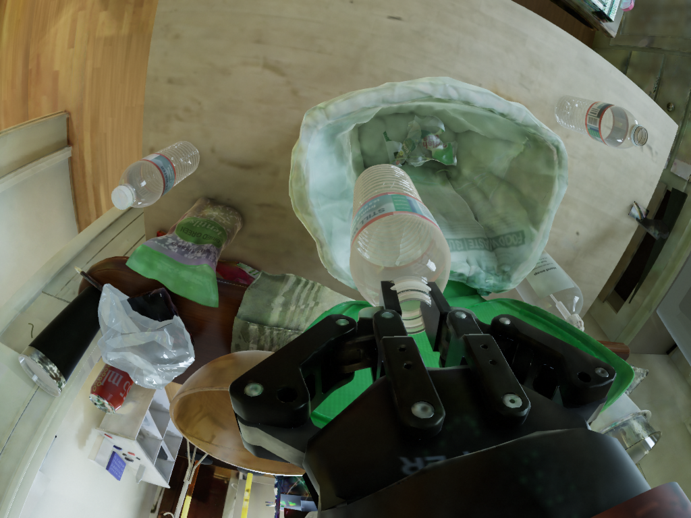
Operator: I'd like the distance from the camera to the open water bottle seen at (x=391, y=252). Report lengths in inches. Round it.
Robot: 7
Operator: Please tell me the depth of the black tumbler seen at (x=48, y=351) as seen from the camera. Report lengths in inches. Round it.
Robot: 12
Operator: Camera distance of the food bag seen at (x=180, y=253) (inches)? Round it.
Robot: 15
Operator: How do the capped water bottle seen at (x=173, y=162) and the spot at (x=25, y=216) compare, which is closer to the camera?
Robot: capped water bottle seen at (x=173, y=162)
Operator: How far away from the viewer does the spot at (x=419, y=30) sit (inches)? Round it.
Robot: 15
